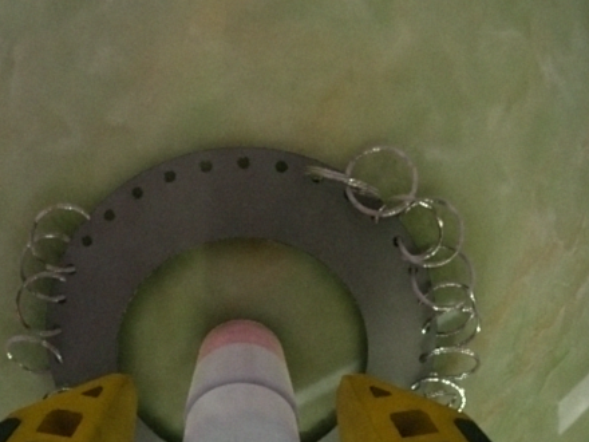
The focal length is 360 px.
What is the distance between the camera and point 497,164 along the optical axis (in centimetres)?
12.4

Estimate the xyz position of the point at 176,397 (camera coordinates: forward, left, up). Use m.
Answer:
(0.112, 0.041, -0.062)

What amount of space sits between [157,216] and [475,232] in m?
0.111

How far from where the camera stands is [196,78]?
106 millimetres

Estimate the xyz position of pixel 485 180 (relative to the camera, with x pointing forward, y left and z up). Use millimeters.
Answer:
(124, -72, 16)

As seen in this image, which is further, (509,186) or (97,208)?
(509,186)

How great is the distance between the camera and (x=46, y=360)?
0.341 feet

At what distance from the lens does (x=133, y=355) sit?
10.9 centimetres

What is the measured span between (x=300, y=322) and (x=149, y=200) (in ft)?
0.205

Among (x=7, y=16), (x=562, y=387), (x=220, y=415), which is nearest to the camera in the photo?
(x=220, y=415)

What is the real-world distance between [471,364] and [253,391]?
0.342ft

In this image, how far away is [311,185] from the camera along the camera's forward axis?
11.0 cm

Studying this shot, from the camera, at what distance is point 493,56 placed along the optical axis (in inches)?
4.78

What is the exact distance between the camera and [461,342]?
5.01 inches

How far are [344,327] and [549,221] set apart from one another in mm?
101

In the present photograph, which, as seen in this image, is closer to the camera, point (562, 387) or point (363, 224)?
point (363, 224)

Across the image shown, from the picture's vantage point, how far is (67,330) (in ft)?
0.325
